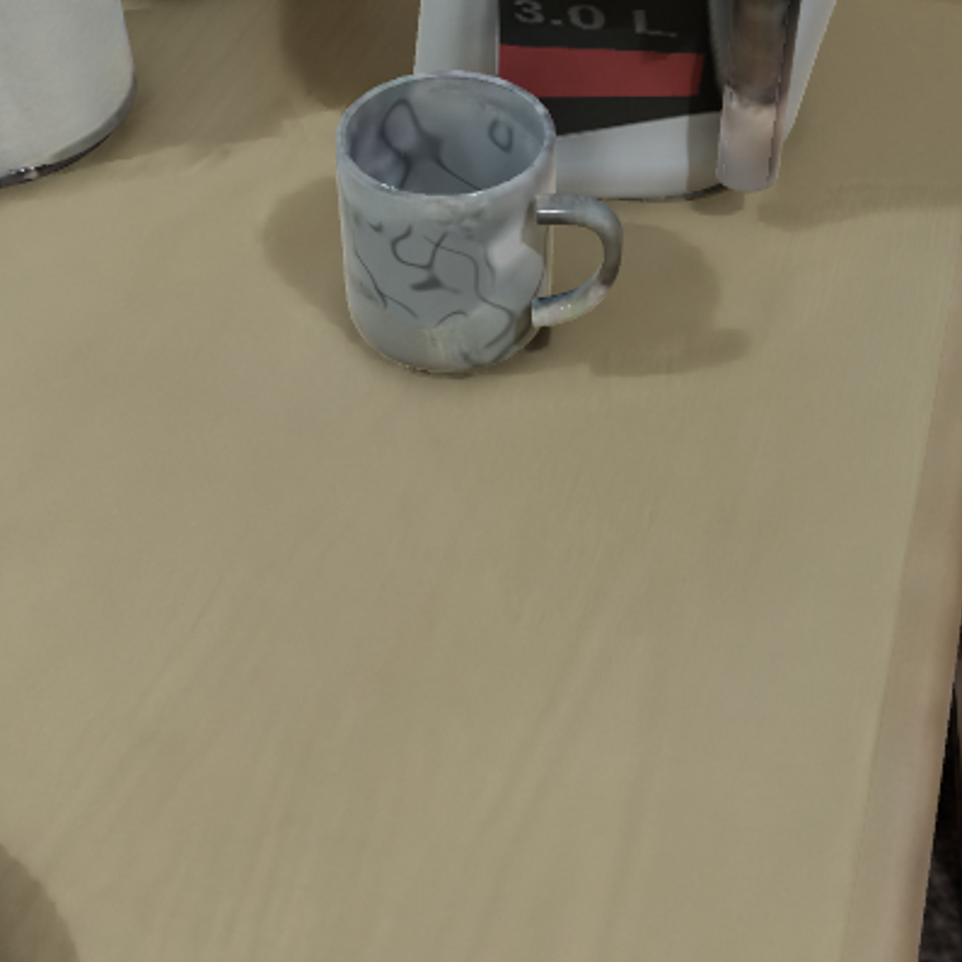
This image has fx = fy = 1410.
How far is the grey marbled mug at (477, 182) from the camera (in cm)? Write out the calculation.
Physical span ≈ 13.1 cm
Endpoints: (468, 72), (493, 364)
Span in the image = √((493 - 468)² + (364 - 72)²) = 293 px
Depth = focal length × physical span / span in the image = 1410 × 13.1 / 293 = 63.0 cm
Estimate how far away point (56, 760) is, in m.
0.518
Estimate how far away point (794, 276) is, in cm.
68.7
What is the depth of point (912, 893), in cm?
48.0
